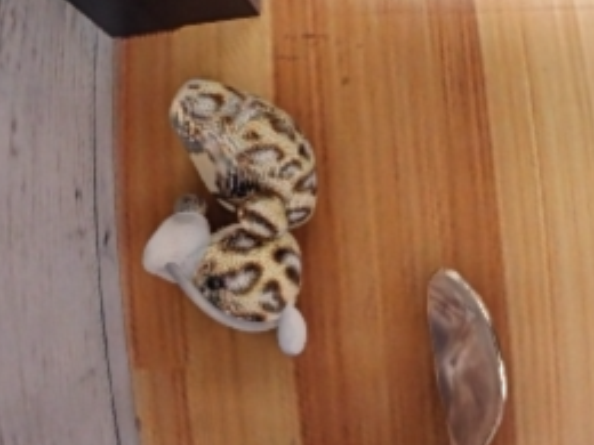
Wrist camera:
depth to the surface at 535,334 = 15.4 cm
deeper of the surface at 286,85 and the spoon at pixel 480,391 = The surface at 286,85
real distance the spoon at pixel 480,391 to the surface at 528,167 = 6.2 cm
depth at the surface at 492,7 = 16.2 cm
